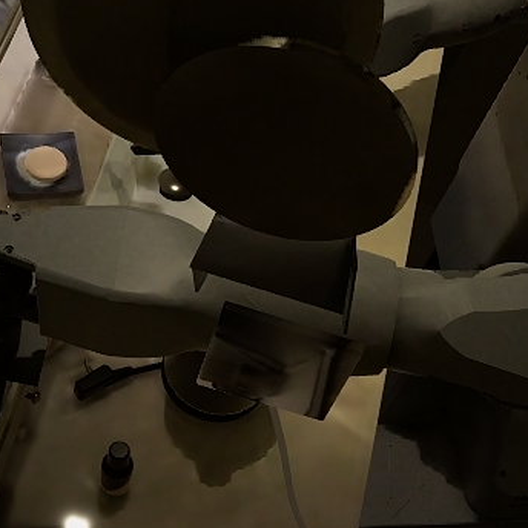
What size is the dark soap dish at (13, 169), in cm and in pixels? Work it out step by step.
Physical span ≈ 8.8 cm
Edge pixels: (3, 168), (79, 163)
Span in pixels = √((79 − 3)² + (168 − 163)²) = 76 px
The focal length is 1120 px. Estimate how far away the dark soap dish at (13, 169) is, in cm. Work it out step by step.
Distance = focal length × physical span / span in pixels = 1120 × 8.8 / 76 = 129.7 cm
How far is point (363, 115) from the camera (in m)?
0.550
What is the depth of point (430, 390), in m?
1.873
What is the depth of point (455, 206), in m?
1.583
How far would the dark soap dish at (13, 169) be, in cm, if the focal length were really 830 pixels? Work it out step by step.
Distance = focal length × physical span / span in pixels = 830 × 8.8 / 76 = 96.1 cm
